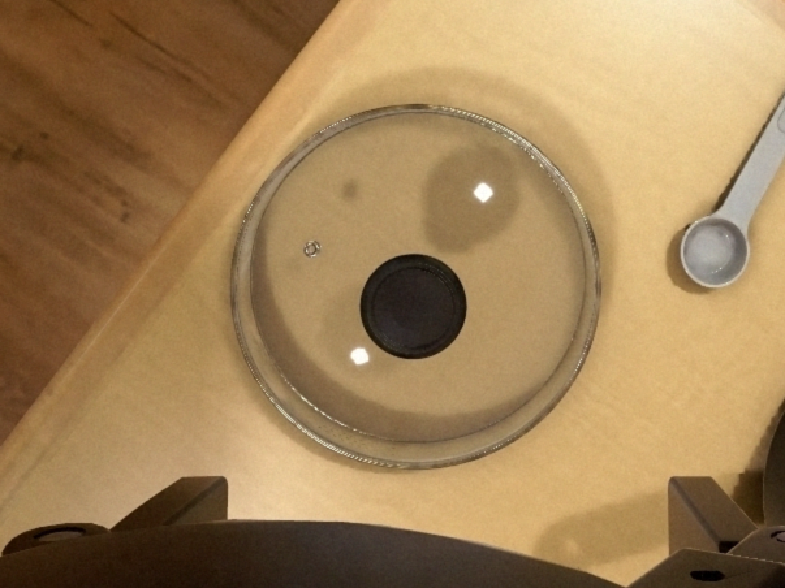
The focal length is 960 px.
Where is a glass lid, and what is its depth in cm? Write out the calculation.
Location: (409, 293)
Endpoints: (230, 286), (601, 286)
Size in the image = 601 - 230 = 371 px
Real size ≈ 20.5 cm
Distance = focal length × real size / size in the image = 960 × 20.5 / 371 = 53.0 cm
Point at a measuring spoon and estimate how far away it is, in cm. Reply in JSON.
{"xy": [701, 251], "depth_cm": 56.9}
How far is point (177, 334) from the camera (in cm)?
55.9
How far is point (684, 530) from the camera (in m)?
0.140
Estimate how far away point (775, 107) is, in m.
0.571
